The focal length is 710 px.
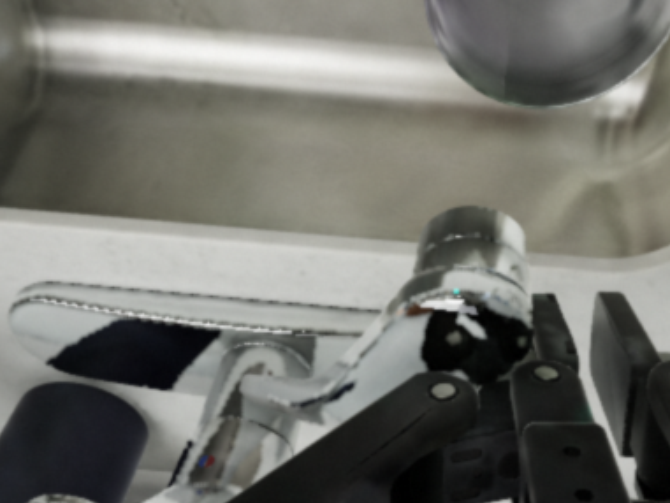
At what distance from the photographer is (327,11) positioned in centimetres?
40.2

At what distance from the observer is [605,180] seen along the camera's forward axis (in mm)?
369

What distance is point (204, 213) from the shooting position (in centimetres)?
34.5

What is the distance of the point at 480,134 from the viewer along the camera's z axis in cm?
40.1

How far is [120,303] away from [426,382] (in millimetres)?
247

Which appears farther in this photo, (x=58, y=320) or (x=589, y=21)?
(x=58, y=320)

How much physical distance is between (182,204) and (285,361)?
0.301 ft

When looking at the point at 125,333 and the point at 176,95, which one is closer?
the point at 125,333

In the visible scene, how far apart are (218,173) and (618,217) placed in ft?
0.67

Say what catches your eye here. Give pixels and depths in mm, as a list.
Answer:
- faucet spout (466,287): 115 mm

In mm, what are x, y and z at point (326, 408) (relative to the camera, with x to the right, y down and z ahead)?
(-2, 35, 155)

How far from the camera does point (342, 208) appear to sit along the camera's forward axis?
0.35 meters

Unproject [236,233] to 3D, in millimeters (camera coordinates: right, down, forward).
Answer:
(-43, -8, 323)

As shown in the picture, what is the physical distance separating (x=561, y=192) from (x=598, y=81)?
10.8 centimetres

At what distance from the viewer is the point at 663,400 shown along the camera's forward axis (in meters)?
0.11

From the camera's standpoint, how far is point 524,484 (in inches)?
3.83

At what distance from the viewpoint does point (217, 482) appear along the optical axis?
10.60 inches

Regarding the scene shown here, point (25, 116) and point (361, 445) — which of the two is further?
point (25, 116)
